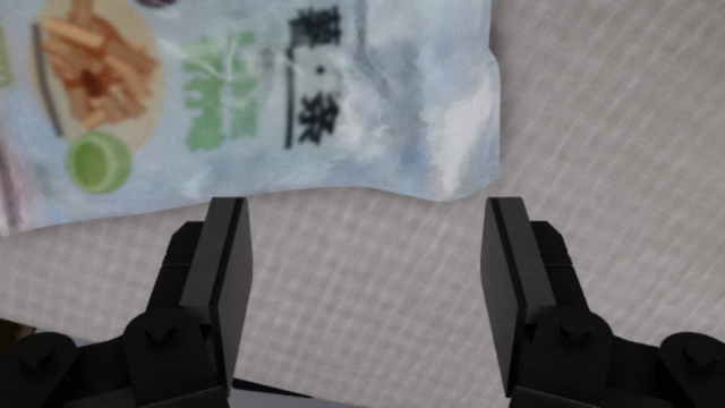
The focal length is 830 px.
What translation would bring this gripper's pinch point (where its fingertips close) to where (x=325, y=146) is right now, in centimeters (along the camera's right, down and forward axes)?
(-1.4, -2.9, 12.7)

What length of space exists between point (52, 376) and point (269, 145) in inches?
7.04

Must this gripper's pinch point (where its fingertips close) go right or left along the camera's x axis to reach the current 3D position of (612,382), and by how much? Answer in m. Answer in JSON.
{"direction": "right", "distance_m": 0.039}

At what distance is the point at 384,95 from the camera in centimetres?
29.7

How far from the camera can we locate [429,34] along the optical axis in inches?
11.15

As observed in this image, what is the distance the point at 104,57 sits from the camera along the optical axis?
0.912 ft

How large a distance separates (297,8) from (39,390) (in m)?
0.176

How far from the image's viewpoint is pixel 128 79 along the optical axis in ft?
0.922

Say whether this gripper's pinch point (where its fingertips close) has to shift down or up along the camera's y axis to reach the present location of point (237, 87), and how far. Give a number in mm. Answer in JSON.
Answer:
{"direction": "up", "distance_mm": 47}

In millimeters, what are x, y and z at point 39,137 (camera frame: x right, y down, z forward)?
(-119, -24, 305)

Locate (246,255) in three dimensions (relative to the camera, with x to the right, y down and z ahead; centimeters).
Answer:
(-2.4, 1.1, 17.2)

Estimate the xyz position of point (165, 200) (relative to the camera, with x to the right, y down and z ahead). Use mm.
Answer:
(-75, -2, 318)

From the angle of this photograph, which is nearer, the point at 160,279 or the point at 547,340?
the point at 547,340

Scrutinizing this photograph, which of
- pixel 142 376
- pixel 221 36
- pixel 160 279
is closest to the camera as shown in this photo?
pixel 142 376

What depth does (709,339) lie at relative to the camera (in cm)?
13.2

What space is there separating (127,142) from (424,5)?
0.115 m

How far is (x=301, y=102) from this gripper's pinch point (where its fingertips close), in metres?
0.122

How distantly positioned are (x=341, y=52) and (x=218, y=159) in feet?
0.199

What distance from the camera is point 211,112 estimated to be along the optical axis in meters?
0.288

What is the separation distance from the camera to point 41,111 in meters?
0.298

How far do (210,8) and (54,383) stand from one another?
0.170 m

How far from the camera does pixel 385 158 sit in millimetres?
313

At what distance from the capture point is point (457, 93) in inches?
11.71

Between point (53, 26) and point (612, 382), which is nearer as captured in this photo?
point (612, 382)

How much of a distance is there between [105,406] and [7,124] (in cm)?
20.7

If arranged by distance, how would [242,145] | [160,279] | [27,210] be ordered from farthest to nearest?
1. [27,210]
2. [242,145]
3. [160,279]

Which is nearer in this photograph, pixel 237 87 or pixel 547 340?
pixel 547 340
